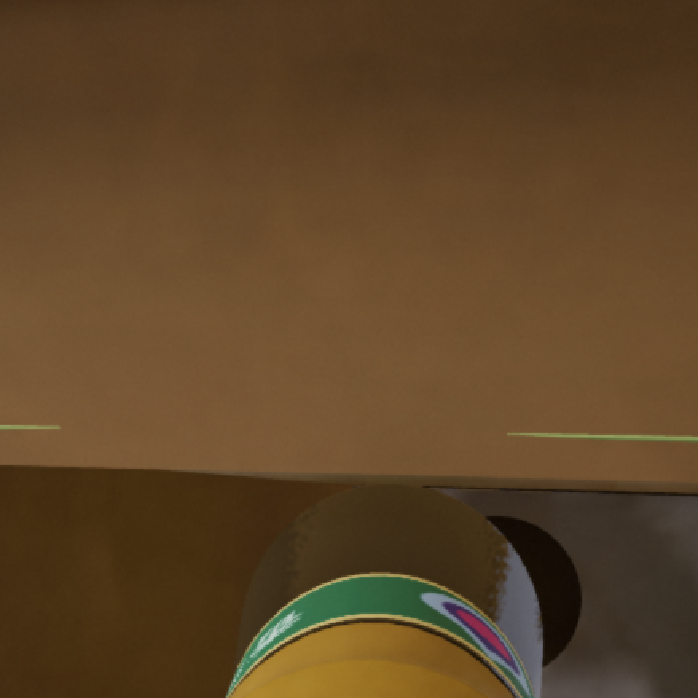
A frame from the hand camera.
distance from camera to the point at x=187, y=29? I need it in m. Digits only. 0.107
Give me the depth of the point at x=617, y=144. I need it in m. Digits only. 0.105
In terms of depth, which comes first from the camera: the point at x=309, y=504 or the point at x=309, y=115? point at x=309, y=115
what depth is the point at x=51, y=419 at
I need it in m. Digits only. 0.159
